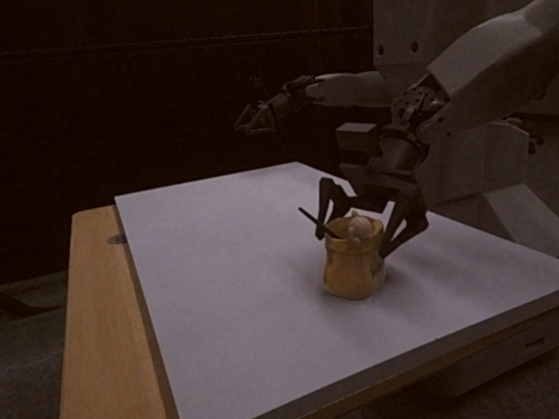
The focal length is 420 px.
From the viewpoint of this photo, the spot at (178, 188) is 1035 millimetres away.
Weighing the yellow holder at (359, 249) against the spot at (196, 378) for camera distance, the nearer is the spot at (196, 378).
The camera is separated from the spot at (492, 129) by 1181 millimetres.
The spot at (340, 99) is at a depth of 1182 millimetres.
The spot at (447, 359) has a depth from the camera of 429 millimetres.
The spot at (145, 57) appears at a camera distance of 1739 millimetres.
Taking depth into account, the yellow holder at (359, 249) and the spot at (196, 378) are 217 millimetres apart.
